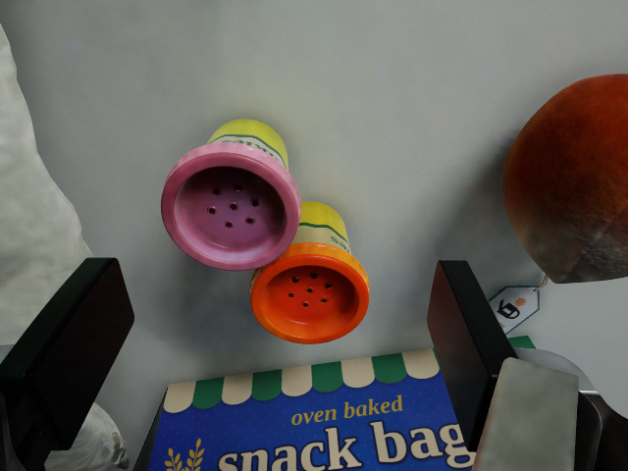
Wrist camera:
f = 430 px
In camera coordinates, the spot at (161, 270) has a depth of 0.24 metres.
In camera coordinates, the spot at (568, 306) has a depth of 0.26 metres.
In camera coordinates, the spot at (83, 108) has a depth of 0.19 metres.
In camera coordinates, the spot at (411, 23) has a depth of 0.17 metres.
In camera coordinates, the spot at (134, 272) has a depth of 0.24 metres.
